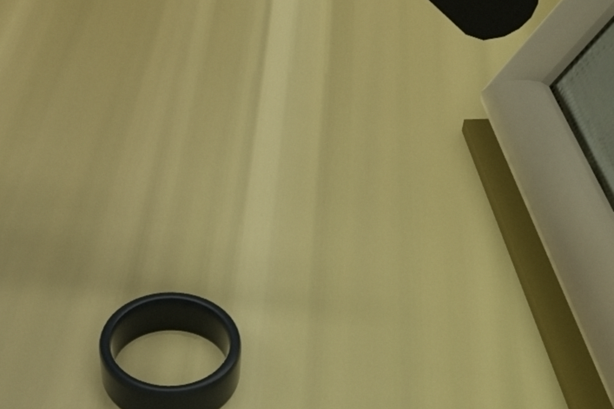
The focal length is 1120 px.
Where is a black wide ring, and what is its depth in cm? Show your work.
Pixel: (159, 398)
Edges: (99, 358), (241, 358)
Span in pixels = 241 − 99 = 142 px
Actual span ≈ 2.3 cm
Depth = focal length × actual span / span in pixels = 1120 × 2.3 / 142 = 18.1 cm
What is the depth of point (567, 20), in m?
0.205
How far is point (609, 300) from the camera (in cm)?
17.2
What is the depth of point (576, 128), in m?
0.200
